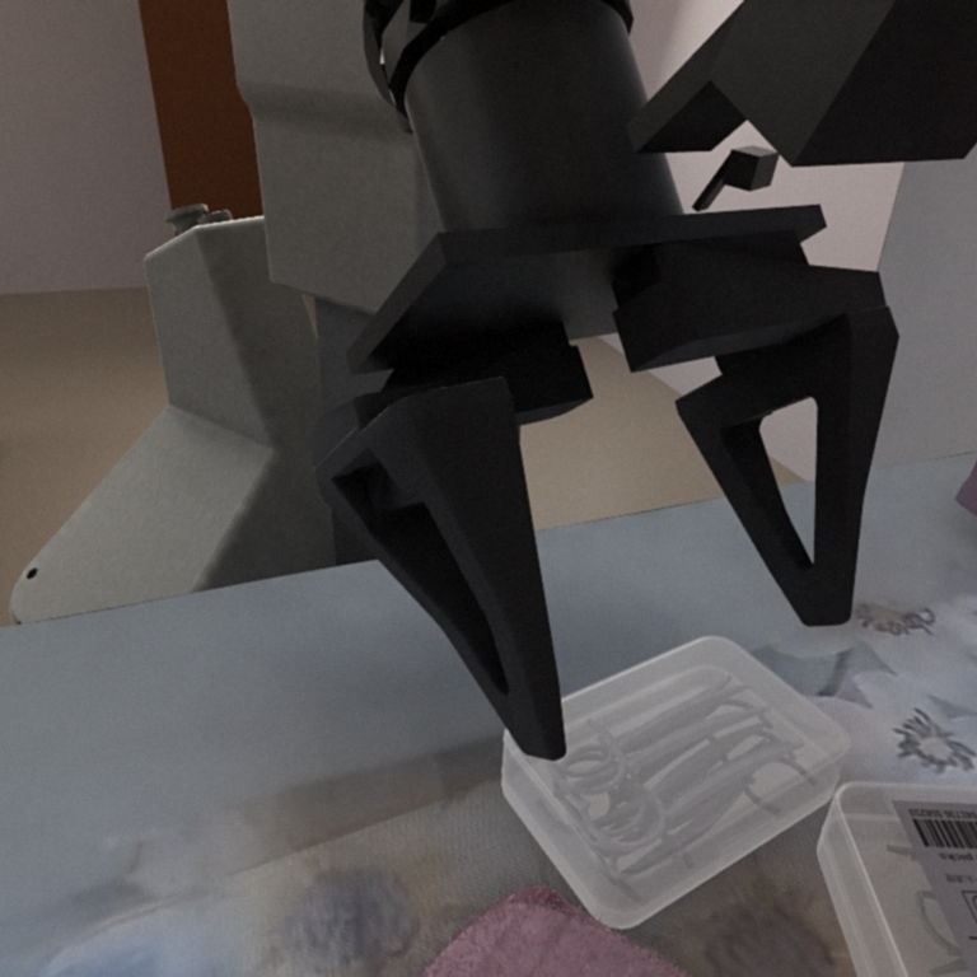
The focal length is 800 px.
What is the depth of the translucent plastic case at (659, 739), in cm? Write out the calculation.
True size ~ 5.5 cm
Opposite edges: (616, 673), (737, 860)
Apparent size = sqrt((737 - 616)**2 + (860 - 673)**2) = 223 px
Distance = focal length * true size / apparent size = 800 * 5.5 / 223 = 19.7 cm
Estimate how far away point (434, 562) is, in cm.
17.8
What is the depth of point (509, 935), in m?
0.153
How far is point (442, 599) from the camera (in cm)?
17.4
